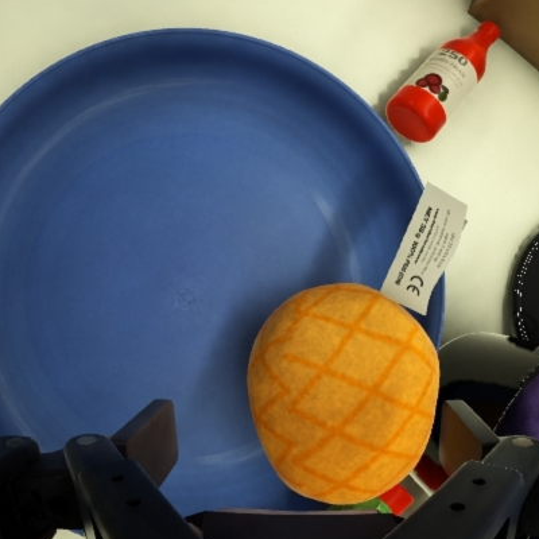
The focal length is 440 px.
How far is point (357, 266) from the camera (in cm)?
23.1
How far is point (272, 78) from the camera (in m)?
0.196
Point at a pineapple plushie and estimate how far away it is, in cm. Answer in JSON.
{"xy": [372, 363], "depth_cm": 15.7}
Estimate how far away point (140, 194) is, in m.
0.194
